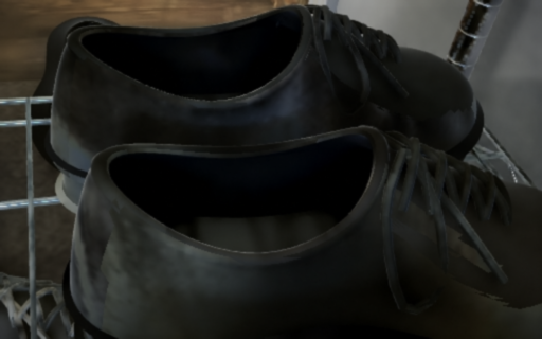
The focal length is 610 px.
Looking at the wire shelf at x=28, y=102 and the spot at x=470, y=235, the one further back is the wire shelf at x=28, y=102.
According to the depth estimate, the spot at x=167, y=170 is 28 cm from the camera.
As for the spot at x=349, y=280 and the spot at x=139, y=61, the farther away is the spot at x=139, y=61.
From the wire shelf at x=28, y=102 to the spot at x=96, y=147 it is 13 cm.
